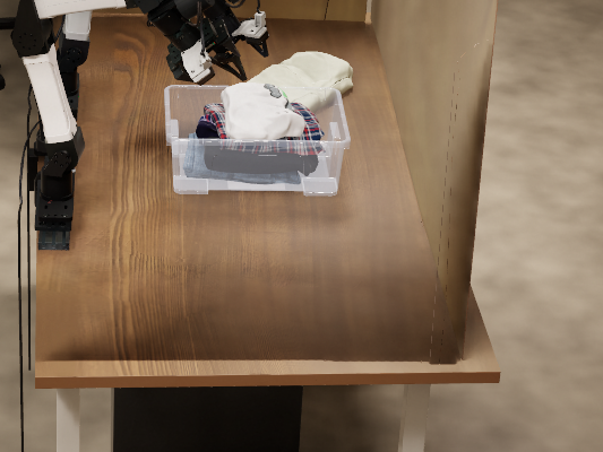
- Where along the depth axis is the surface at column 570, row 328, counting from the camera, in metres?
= 5.41
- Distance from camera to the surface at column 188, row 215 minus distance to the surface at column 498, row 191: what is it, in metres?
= -1.77
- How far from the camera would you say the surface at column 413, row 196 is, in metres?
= 4.43
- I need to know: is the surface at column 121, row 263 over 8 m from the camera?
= Nope
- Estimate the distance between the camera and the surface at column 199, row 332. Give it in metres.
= 3.89
